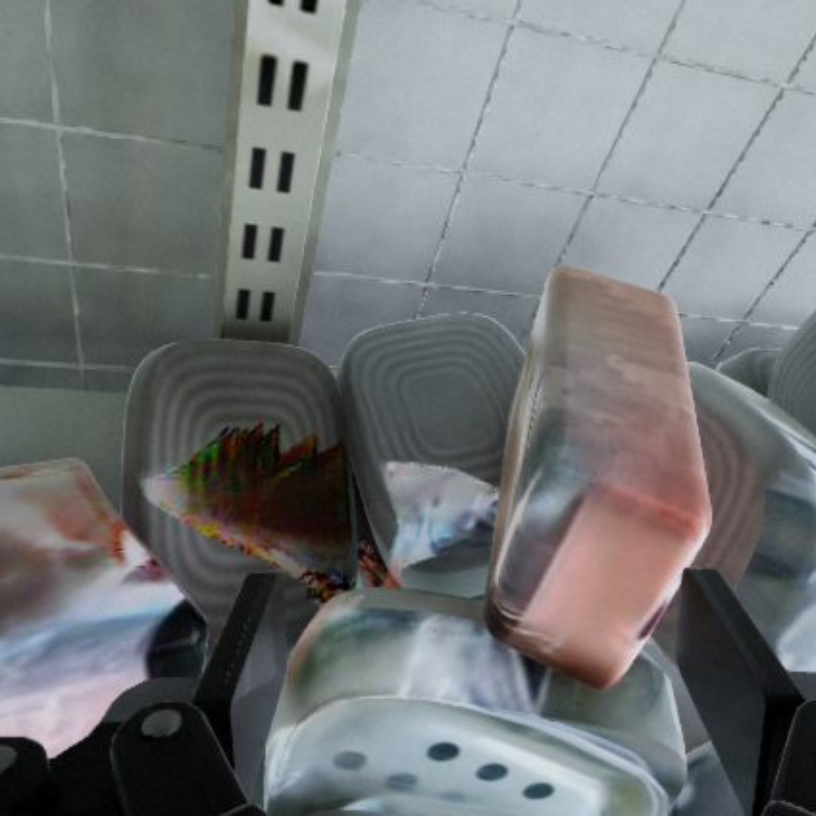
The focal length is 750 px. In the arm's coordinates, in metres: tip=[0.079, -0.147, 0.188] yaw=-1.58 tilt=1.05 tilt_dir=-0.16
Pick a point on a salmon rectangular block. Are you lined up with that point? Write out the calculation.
Salmon rectangular block: at (601, 549)
Going straight down, the gripper lands at: (364, 772)
Gap right in the picture ~ 0.039 m
Gap up in the picture ~ 0.025 m
Picture right, in the arm's axes = (cos(yaw), sin(yaw)) = (cos(-1.58), sin(-1.58)) = (-0.009, -1.000)
Picture up, in the arm's axes = (-sin(yaw), cos(yaw)) = (1.000, -0.009)
Move = gap right * picture right + gap up * picture up = 0.039 * (-0.009, -1.000) + 0.025 * (1.000, -0.009) = (0.025, -0.039) m
Target = tip + move = (0.079, -0.147) + (0.025, -0.039) = (0.104, -0.186) m
Distance to move = sqrt(0.025**2 + (-0.039)**2) = 0.046 m
Lined up (within 0.02 m)? 0.046 >= 0.02, so no
